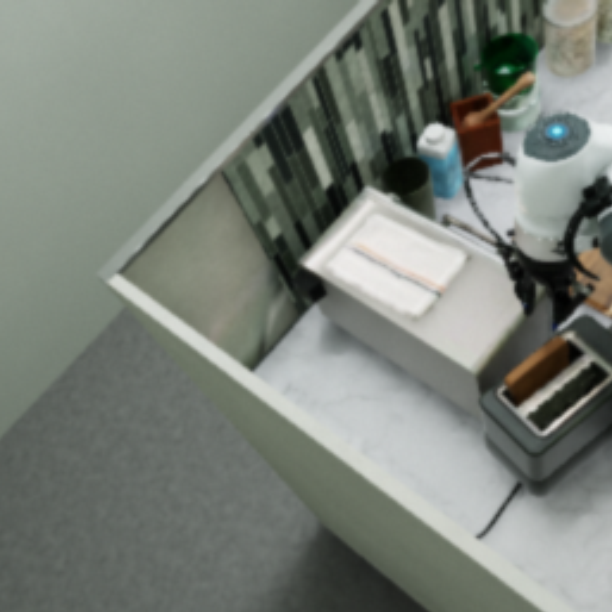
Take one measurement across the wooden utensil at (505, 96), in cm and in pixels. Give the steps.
Actual size ≈ 17.4 cm
Endpoints: (462, 128), (534, 76)
Size in the image = √((534 − 462)² + (128 − 76)²) = 89 px
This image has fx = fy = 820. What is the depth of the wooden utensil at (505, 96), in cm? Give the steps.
Distance = focal length × actual size / size in the image = 820 × 17.4 / 89 = 160.3 cm
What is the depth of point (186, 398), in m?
2.668
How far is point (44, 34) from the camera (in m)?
2.166
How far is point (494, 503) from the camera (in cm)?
137.0
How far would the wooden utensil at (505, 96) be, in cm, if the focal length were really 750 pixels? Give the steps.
Distance = focal length × actual size / size in the image = 750 × 17.4 / 89 = 146.6 cm
